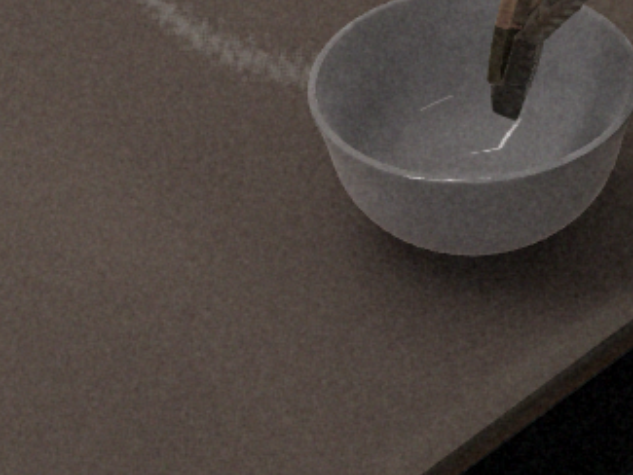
The spot at pixel (127,74) has a depth from the camera of 0.717 m.
The spot at pixel (306,49) is at a depth of 0.718 m.
The estimated depth of the spot at pixel (139,12) from the camera is 0.758 m.
